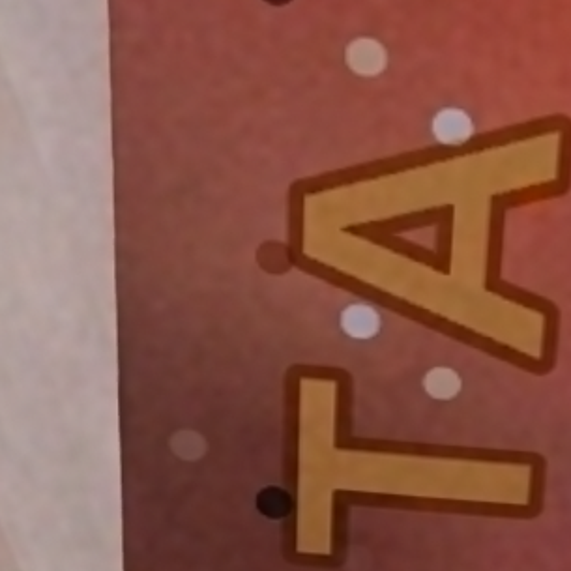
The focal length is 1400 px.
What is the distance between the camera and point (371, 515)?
3.38 inches

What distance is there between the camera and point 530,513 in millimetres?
86

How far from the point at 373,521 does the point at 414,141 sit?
0.024 metres

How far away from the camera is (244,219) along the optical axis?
0.080m

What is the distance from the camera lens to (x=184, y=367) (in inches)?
3.28

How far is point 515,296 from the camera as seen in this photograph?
0.266 ft

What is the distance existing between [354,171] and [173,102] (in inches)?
0.42

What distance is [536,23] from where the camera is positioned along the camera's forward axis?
0.250 feet

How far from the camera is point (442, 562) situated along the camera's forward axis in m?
0.087

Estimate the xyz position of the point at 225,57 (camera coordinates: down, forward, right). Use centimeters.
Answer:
(-1.2, 7.7, -0.3)

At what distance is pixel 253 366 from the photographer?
0.272ft

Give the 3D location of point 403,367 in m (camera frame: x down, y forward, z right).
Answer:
(0.005, 0.083, 0.007)

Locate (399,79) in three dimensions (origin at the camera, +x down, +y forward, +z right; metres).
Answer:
(-0.011, 0.077, 0.006)

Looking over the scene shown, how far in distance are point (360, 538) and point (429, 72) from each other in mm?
29

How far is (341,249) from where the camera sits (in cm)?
8.0
